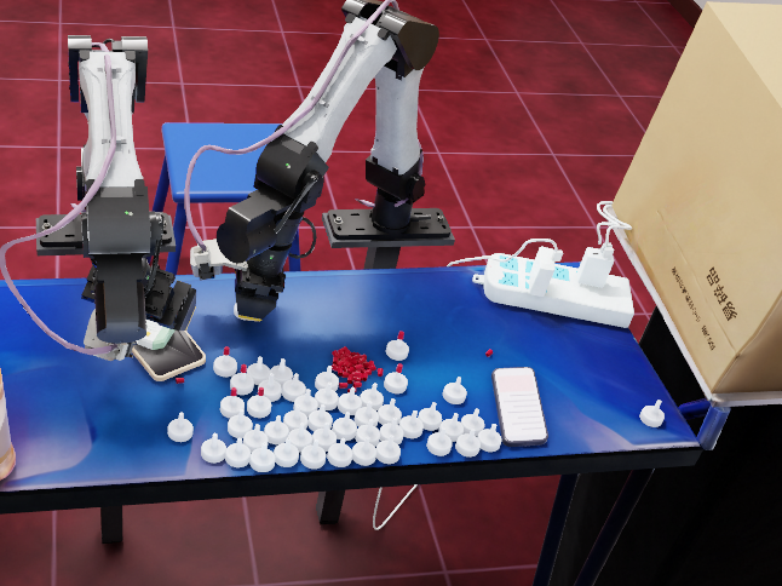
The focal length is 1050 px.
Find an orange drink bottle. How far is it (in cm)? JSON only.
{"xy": [0, 451], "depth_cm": 123.2}
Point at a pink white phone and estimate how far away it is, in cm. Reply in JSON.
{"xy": [518, 380], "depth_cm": 150.0}
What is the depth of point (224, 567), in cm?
214.7
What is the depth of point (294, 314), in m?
1.559
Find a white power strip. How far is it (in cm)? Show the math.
Location: (610, 309)
Endpoints: (482, 274), (632, 304)
Size in the image = √((632 - 482)² + (304 - 274)²) = 153 px
Physical size ≈ 23.6 cm
Depth = focal length · physical size / size in the image = 1050 · 23.6 / 153 = 162.0 cm
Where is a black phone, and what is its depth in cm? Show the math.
Location: (156, 366)
Endpoints: (142, 365), (196, 343)
Size in the image = √((196 - 142)² + (365 - 343)²) = 58 px
Physical size ≈ 8.5 cm
Depth = focal length · physical size / size in the image = 1050 · 8.5 / 58 = 153.9 cm
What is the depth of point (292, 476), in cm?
133.6
